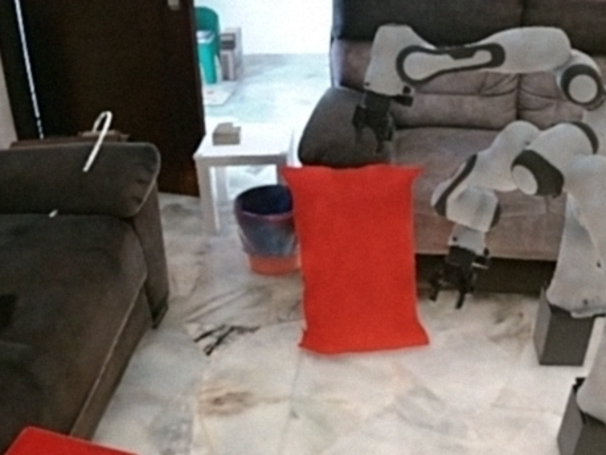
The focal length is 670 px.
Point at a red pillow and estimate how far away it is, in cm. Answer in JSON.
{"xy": [356, 304], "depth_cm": 189.7}
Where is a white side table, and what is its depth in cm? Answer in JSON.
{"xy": [259, 136], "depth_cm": 256.7}
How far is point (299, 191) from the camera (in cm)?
182.8
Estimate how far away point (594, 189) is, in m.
1.201
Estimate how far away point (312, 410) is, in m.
1.806
